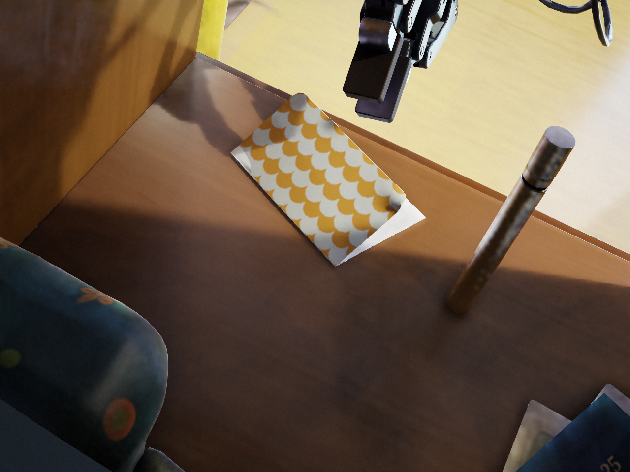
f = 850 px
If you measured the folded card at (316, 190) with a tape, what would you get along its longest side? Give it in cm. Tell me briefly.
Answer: 9.3 cm.
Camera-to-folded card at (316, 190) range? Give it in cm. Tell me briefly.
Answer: Maybe 45.1 cm.
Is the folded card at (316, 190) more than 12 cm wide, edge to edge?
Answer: No
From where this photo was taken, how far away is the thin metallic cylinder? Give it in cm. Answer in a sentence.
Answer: It's roughly 34.8 cm from the lens.
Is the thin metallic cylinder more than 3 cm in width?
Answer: No
